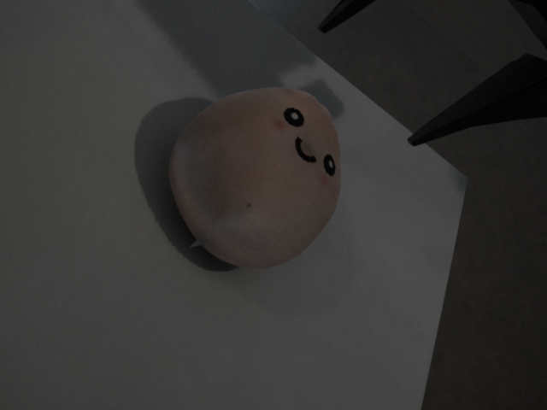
I'm wondering how far the pink dumpling toy at (255,149) is from the spot at (444,327). Measure in centimetres. Leave out the unit. Answer: 134
I'm wondering how far the spot at (450,246) is from the spot at (493,349). Measure in centimetres. Leave out the unit. Answer: 120
I'm wondering how far the spot at (136,234) is from the spot at (161,381). Measure in centimetres. Leave out the unit. Answer: 8
I'm wondering how far the spot at (142,392) is from the spot at (420,395). Measure in centimetres. Leave out the unit. Answer: 19
The pink dumpling toy at (255,149): less than 200cm from camera? Return a boolean. Answer: True
Please report the distance between the lens and the spot at (493,349). Measure in centimetres. Leave out the unit. Answer: 225
